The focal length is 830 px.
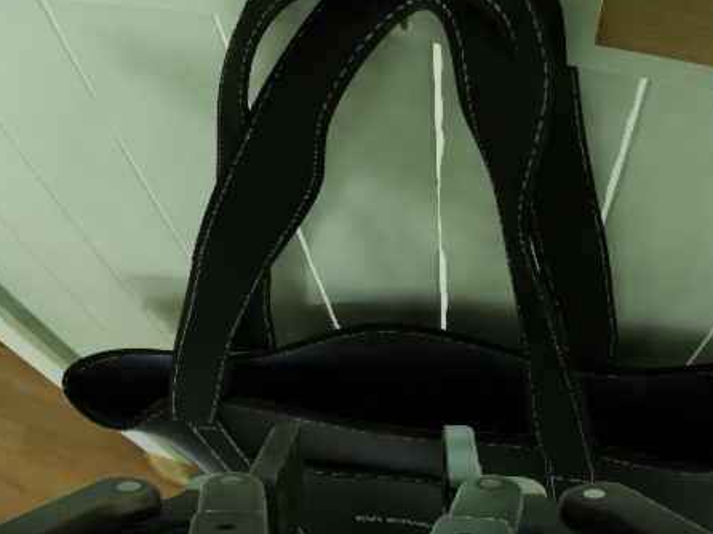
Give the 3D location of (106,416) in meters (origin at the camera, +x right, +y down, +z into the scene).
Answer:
(-0.181, 0.108, 0.576)

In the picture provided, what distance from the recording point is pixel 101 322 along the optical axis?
2.481 ft

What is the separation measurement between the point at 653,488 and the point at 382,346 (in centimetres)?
18.7

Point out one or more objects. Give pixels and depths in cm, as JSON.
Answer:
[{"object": "black bag", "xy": [545, 187], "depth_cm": 29.5}]

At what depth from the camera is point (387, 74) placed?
0.314 meters

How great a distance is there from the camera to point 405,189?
0.389 m

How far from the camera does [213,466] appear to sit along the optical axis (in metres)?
0.608

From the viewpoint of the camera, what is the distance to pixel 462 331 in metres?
0.531

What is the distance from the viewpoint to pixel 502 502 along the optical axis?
139mm

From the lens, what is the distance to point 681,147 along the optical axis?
0.302m

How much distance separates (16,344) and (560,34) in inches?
31.51

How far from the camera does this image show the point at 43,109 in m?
0.415

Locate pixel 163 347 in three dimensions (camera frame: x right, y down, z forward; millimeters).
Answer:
(-183, 77, 771)

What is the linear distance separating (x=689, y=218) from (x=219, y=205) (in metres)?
0.202
